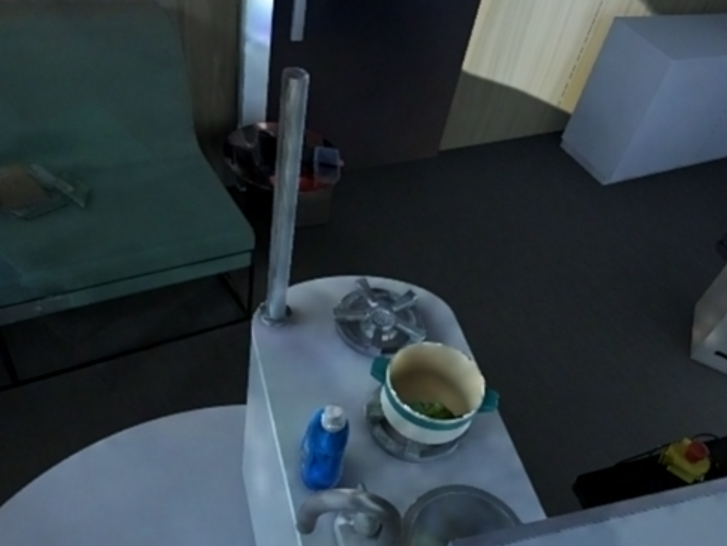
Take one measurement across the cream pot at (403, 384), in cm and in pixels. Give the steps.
Actual size ≈ 13.1 cm
Opposite edges: (383, 409), (481, 374)
Apparent size = sqrt((481 - 383)^2 + (409 - 374)^2) = 104 px
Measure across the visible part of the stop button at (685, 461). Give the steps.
Actual size ≈ 9.1 cm
Opposite edges: (662, 450), (705, 472)
Apparent size = sqrt((705 - 662)^2 + (472 - 450)^2) = 48 px
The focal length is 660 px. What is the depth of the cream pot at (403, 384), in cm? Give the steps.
Depth = focal length * actual size / apparent size = 660 * 13.1 / 104 = 83.1 cm
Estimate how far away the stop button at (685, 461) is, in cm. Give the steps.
Depth = focal length * actual size / apparent size = 660 * 9.1 / 48 = 125.1 cm
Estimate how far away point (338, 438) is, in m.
0.702
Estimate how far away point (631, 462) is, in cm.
132.5
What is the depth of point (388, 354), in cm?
91.3
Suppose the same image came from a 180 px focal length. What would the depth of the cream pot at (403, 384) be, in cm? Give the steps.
Depth = focal length * actual size / apparent size = 180 * 13.1 / 104 = 22.7 cm
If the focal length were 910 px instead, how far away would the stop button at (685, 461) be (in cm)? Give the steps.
Depth = focal length * actual size / apparent size = 910 * 9.1 / 48 = 172.5 cm
